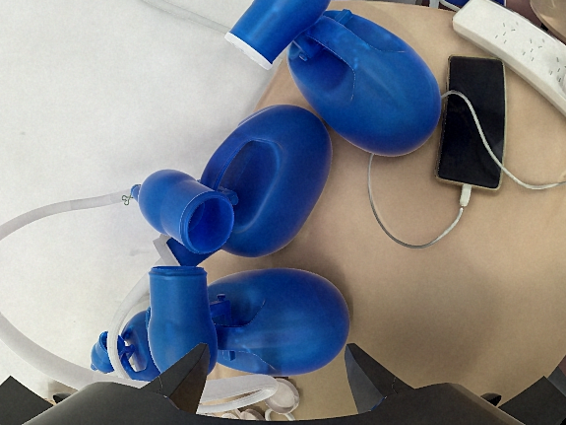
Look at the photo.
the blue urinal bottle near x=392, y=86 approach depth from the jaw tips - 0.12 metres
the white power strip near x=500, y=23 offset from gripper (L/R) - 0.28 metres to the right
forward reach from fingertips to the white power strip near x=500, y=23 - 0.11 metres
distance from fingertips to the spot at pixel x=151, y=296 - 0.15 metres
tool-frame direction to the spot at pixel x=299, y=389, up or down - down
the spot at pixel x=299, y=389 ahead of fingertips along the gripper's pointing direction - 0.15 metres
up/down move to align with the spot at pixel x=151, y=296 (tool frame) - 0.03 metres down
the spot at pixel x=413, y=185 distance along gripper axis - 0.16 metres
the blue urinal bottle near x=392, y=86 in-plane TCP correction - 0.10 metres to the right and 0.16 metres up
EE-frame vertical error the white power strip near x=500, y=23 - 0.27 metres up
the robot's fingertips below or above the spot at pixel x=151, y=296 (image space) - below
